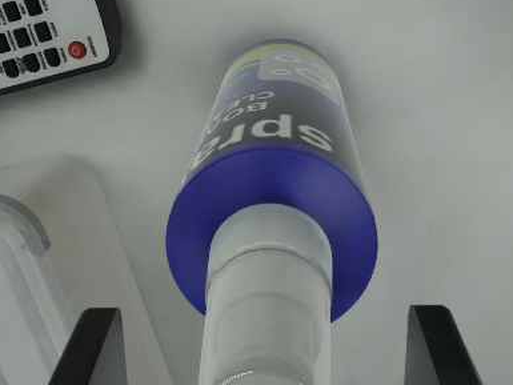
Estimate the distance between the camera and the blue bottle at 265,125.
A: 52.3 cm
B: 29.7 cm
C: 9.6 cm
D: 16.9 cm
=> D
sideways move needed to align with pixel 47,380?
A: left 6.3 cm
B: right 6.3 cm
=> A
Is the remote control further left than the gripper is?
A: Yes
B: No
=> A
